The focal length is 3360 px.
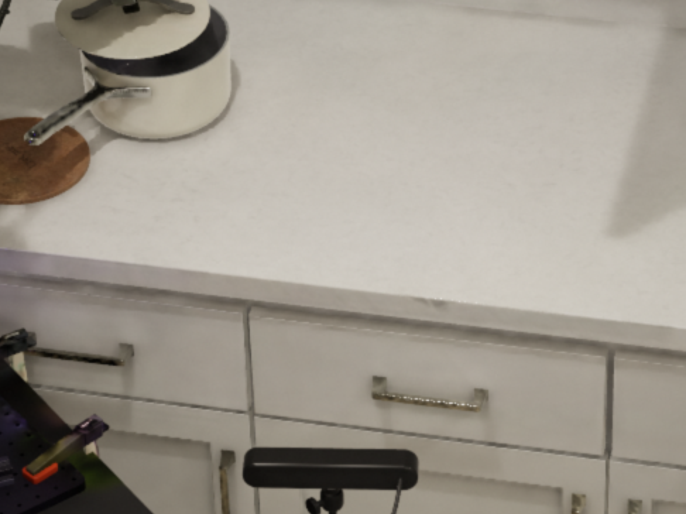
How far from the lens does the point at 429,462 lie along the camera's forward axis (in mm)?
4322

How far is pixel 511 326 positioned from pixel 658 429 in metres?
0.237

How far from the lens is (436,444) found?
14.107 ft

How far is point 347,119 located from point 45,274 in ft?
1.550

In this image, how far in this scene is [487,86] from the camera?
449.3 cm

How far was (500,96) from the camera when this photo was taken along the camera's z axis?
4.475 metres

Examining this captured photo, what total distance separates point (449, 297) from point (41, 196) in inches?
22.10

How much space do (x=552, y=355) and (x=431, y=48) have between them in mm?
587

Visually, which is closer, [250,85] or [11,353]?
[11,353]

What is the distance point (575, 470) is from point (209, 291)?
0.520 metres

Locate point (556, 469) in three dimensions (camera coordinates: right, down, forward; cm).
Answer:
(27.3, 27.1, 428.1)

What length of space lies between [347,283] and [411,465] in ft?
2.816

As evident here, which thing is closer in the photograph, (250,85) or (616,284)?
(616,284)

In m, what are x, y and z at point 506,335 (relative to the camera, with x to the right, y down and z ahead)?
(0.203, 0.098, 4.191)

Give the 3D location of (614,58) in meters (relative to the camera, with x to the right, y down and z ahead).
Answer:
(0.367, -0.268, 4.537)

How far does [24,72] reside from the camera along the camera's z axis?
179.19 inches

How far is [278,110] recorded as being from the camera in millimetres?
4464

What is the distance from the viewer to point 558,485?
4296mm

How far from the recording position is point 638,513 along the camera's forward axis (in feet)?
14.044

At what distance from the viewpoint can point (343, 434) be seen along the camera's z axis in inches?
170.28

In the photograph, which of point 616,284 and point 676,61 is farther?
point 676,61
